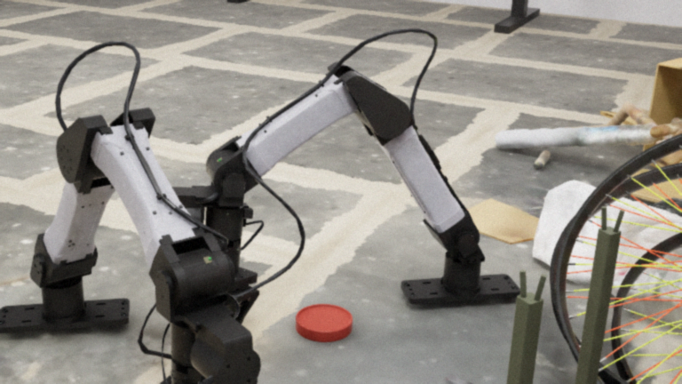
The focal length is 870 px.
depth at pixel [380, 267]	162 centimeters
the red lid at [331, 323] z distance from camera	139 centimeters
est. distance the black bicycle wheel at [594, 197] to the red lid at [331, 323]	46 centimeters
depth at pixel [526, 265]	165 centimeters
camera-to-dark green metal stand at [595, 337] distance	97 centimeters
